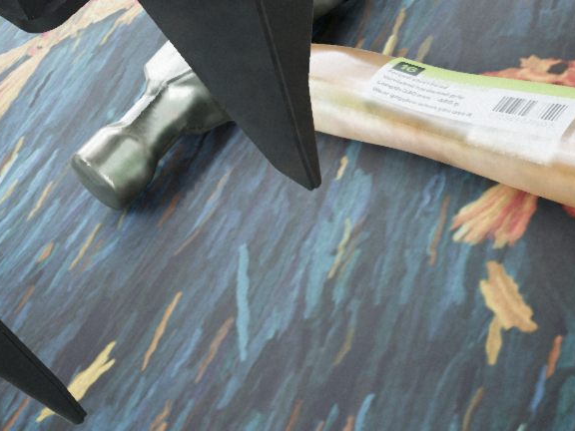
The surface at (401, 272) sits 13.4 in from the camera.
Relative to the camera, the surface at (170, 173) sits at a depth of 17.1 in.
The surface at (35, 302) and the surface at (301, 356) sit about 4.7 in from each other.
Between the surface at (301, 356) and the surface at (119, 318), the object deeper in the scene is the surface at (119, 318).
